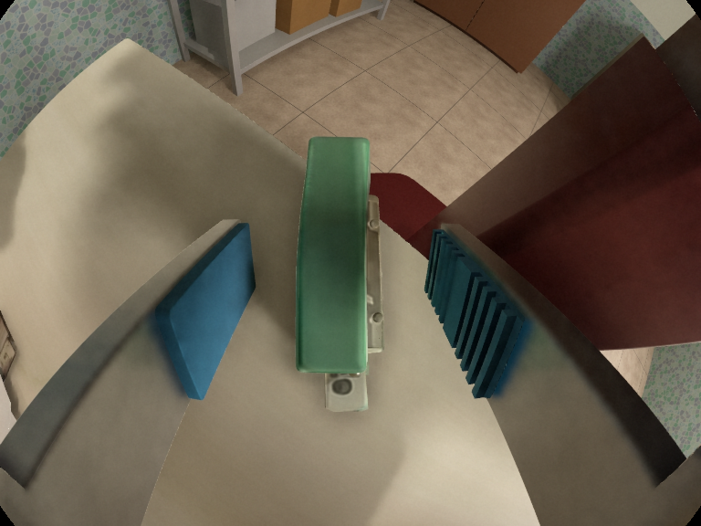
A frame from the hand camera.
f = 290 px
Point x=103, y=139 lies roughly 15.3 centimeters from the fingertips.
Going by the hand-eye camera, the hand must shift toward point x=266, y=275 down.
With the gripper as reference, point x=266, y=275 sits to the left.
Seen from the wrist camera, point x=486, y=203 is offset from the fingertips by 11.0 centimeters right.
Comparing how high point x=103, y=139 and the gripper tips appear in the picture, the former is higher.
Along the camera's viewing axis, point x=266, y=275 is 11.6 centimeters out.
